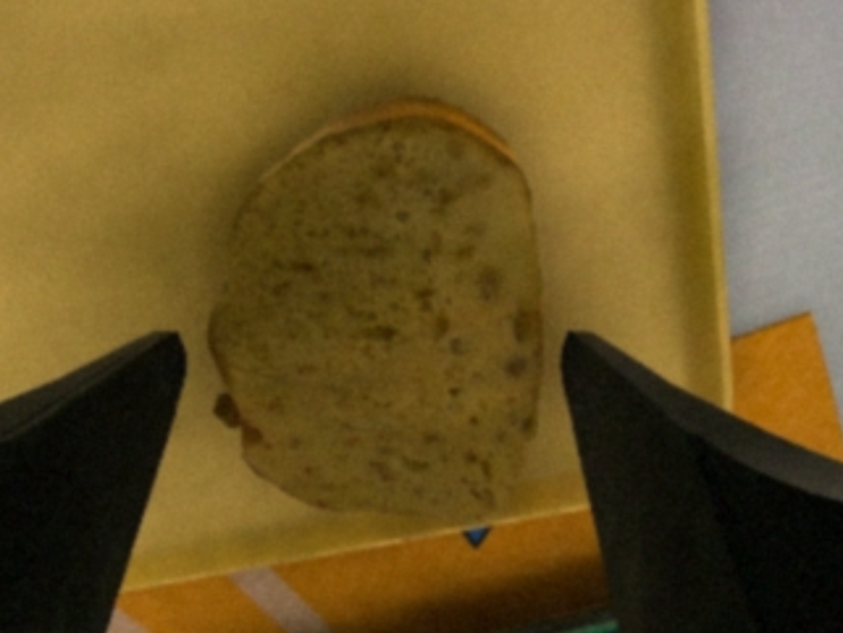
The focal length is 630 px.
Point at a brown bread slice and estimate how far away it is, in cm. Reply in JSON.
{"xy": [311, 340], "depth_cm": 14.7}
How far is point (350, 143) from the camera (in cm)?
12.2
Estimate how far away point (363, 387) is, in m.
0.15
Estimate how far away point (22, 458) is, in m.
0.09
